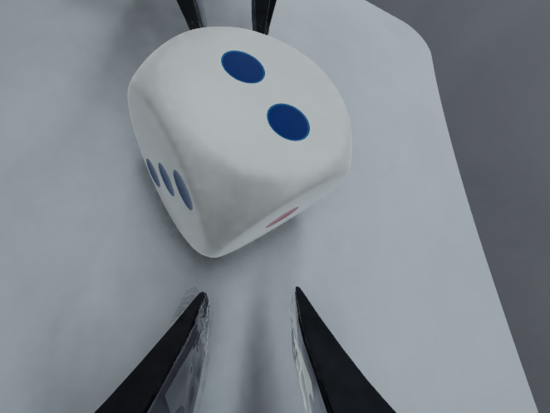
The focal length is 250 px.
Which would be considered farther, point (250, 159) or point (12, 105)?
point (12, 105)

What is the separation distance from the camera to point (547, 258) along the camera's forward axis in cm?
44.6

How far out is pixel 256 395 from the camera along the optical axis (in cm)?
13.1

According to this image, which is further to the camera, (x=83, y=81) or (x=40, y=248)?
(x=83, y=81)

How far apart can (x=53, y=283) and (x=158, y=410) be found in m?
0.090

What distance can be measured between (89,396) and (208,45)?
0.496 feet

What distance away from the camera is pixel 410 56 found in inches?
13.53

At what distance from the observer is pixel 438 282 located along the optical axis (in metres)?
0.204

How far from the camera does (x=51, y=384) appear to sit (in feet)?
0.350

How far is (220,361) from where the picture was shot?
0.428 feet

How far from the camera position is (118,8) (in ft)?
0.620

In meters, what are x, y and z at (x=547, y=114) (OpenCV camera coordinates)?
(0.545, -0.185, 0.485)

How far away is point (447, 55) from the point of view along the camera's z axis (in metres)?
0.739

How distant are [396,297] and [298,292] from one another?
121 mm

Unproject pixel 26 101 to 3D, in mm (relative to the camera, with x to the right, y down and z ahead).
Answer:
(-138, -59, 142)

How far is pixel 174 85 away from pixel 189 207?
0.143 feet

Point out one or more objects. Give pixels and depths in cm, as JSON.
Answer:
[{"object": "white die", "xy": [275, 131], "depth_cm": 9.0}]

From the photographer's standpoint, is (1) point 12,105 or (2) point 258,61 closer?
(2) point 258,61
